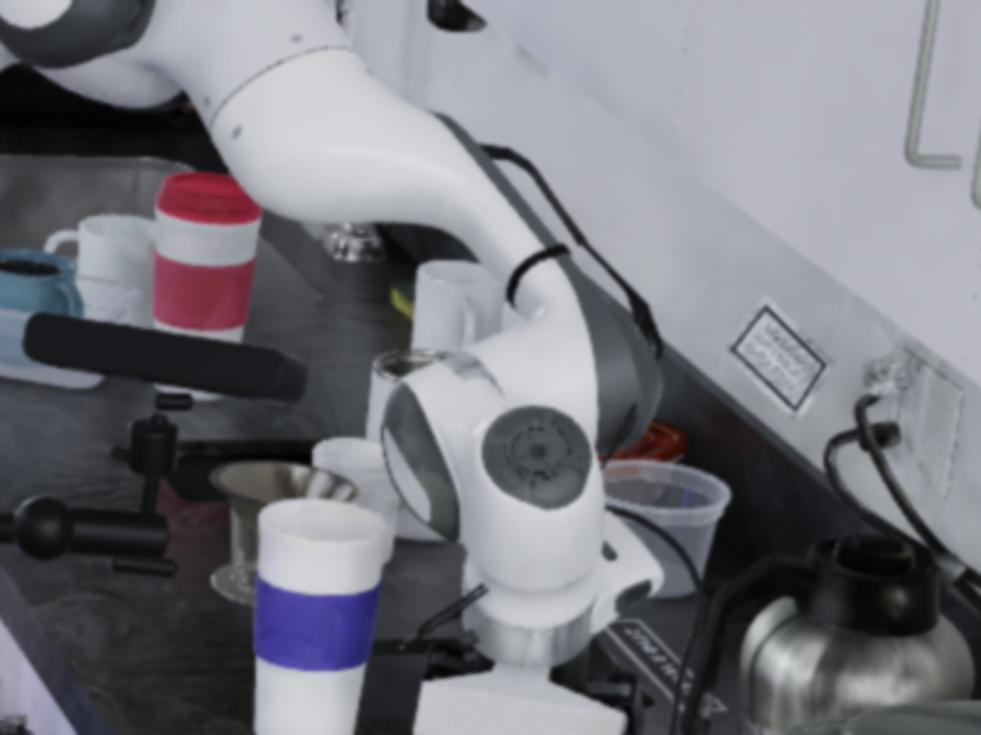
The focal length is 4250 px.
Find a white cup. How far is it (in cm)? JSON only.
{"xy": [335, 610], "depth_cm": 286.2}
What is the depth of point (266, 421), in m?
3.568
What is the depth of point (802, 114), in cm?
254.5
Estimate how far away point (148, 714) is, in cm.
294.7
